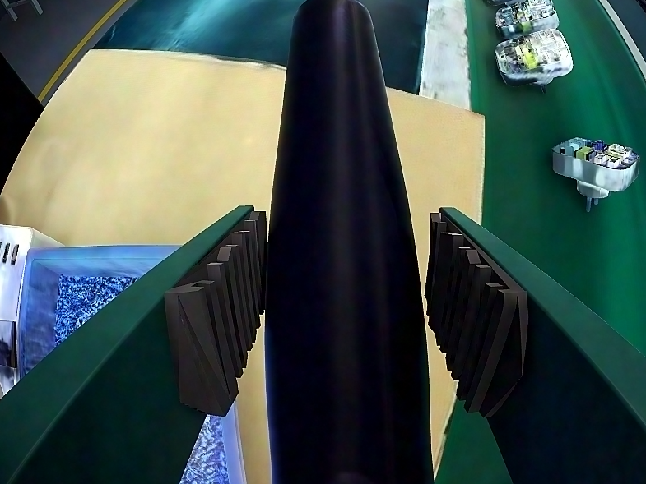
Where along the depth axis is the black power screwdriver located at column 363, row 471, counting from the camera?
About 2.0 inches.
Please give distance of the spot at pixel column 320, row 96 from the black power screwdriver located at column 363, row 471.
About 3.5 inches.
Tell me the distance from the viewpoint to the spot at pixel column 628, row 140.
About 10.9 inches.
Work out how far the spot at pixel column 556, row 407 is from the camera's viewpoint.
About 1.0 inches.
